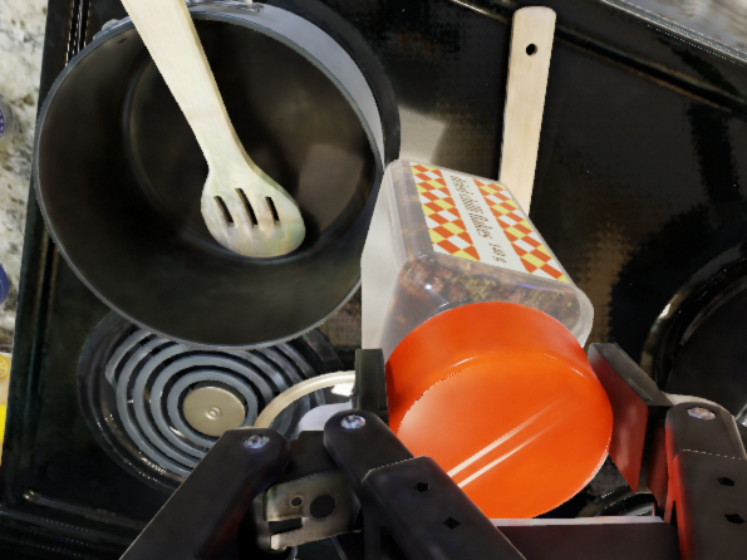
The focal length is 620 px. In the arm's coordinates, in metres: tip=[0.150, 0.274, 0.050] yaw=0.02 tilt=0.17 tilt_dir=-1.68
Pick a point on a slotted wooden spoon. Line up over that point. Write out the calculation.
Slotted wooden spoon: at (196, 93)
Spot straight below the gripper: (475, 349)
Offset right in the picture ≈ -0.116 m
Offset up in the picture ≈ 0.047 m
Picture right, in the arm's axes = (cos(yaw), sin(yaw)) = (cos(0.02), sin(0.02)) = (1.000, 0.020)
Picture up, in the arm's axes = (-sin(yaw), cos(yaw)) = (-0.020, 1.000)
Move = offset right · picture right + offset up · picture up = -0.116 · (1.000, 0.020) + 0.047 · (-0.020, 1.000) = (-0.117, 0.045) m
Target = tip + move = (0.150, 0.274) + (-0.117, 0.045) = (0.033, 0.319) m
Distance to move = √((-0.117)² + 0.045²) = 0.125 m
Already lined up (within 0.02 m)? 0.125 ≥ 0.02, so no
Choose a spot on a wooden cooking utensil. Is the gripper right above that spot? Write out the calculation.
Wooden cooking utensil: at (515, 172)
Spot straight below the gripper: (475, 349)
Offset right in the picture ≈ 0.064 m
Offset up in the picture ≈ -0.025 m (as if seen from straight overhead; perspective puts the point's pixel above the landing spot)
Picture right, in the arm's axes = (cos(yaw), sin(yaw)) = (cos(0.02), sin(0.02)) = (1.000, 0.020)
Picture up, in the arm's axes = (-sin(yaw), cos(yaw)) = (-0.020, 1.000)
Move = offset right · picture right + offset up · picture up = 0.064 · (1.000, 0.020) + (-0.025) · (-0.020, 1.000) = (0.065, -0.024) m
Target = tip + move = (0.150, 0.274) + (0.065, -0.024) = (0.215, 0.250) m
Distance to move = √(0.065² + (-0.024)²) = 0.069 m
Lined up (within 0.02 m)? 0.069 ≥ 0.02, so no
